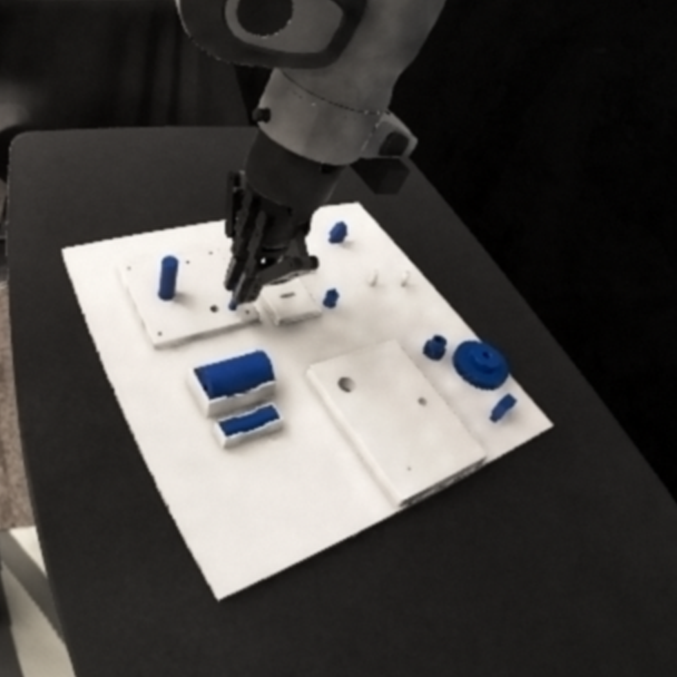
<question>In terms of depth, which comes first from the camera: the large blue gear at (483, 358) or the thick blue cylinder at (249, 378)?</question>
<answer>thick blue cylinder</answer>
<question>In terms of depth, which comes first from the camera: the spot at pixel (196, 289) or the spot at pixel (68, 614)?</question>
<answer>spot at pixel (68, 614)</answer>
<question>In terms of depth, which comes first from the camera: the spot at pixel (22, 35) or the spot at pixel (316, 541)?</question>
<answer>spot at pixel (316, 541)</answer>
<question>How much distance separates the camera from the spot at pixel (305, 592), in mm? Number only.</question>
<answer>415</answer>
<question>The spot at pixel (396, 661) — depth, in mm? Number only.</question>
<answer>392</answer>
